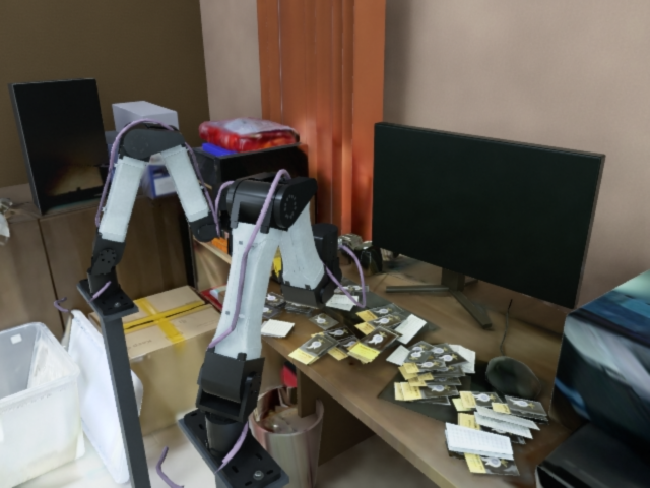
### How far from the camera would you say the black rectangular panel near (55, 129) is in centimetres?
180 cm

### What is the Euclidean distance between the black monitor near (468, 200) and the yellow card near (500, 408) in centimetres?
43 cm

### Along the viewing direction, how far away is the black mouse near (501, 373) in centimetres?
98 cm

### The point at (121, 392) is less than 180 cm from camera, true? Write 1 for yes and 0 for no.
1

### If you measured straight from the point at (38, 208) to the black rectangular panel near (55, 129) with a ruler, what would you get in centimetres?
30 cm

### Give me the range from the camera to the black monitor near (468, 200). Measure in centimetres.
115 cm

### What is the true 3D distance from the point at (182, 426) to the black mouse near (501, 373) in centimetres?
55 cm

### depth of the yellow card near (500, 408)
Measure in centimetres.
91 cm

